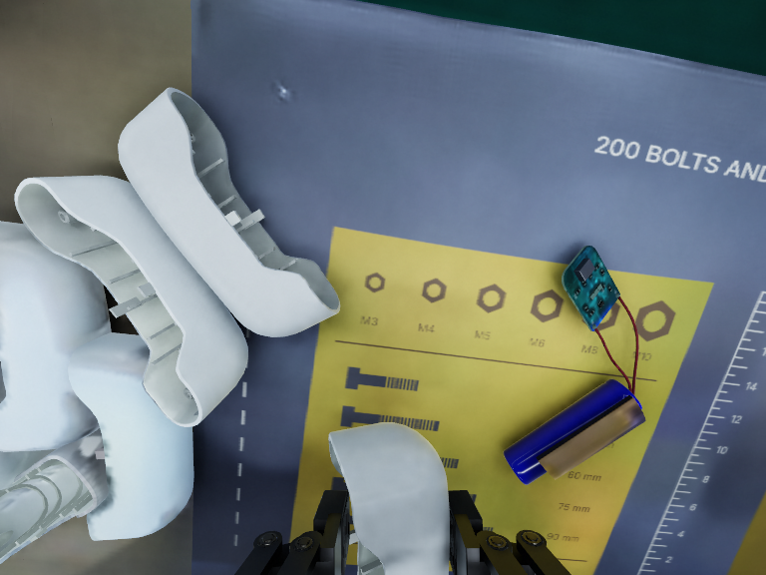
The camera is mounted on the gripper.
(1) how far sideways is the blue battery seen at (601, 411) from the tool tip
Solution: 3.9 inches to the right
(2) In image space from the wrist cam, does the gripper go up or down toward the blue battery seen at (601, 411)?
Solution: Up
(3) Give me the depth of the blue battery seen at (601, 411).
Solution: 6.0 inches
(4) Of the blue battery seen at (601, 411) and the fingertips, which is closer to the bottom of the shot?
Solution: The fingertips
